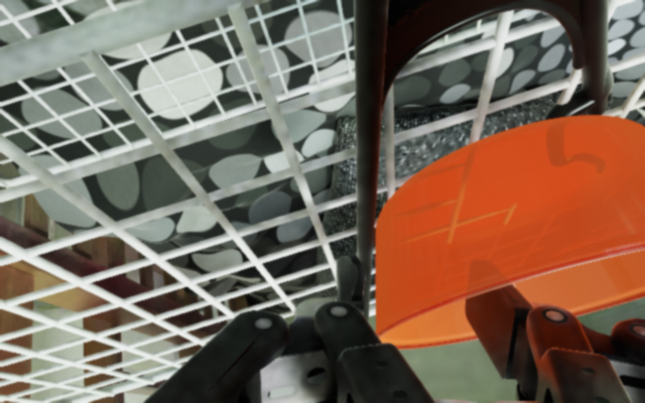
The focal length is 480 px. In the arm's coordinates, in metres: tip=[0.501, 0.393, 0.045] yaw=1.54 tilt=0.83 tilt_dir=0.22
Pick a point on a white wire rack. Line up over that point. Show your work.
White wire rack: at (223, 113)
Going straight down, the gripper lands at: (388, 217)
Error right in the image ≈ -0.059 m
Error up in the image ≈ -0.147 m, after correcting for the viewing angle (in raw pixels, the point is above the landing spot)
Image right, in the arm's axes = (cos(yaw), sin(yaw)) = (cos(1.54), sin(1.54)) = (0.031, 1.000)
Image up, in the arm's axes = (-sin(yaw), cos(yaw)) = (-1.000, 0.031)
Move = error right × image right + error up × image up = -0.059 × (0.031, 1.000) + (-0.147) × (-1.000, 0.031) = (0.145, -0.064) m
New position = tip + move = (0.501, 0.393) + (0.145, -0.064) = (0.646, 0.329) m
Distance to move = √(0.145² + (-0.064)²) = 0.158 m
Lined up to begin with (within 0.02 m)? 0.158 ≥ 0.02, so no
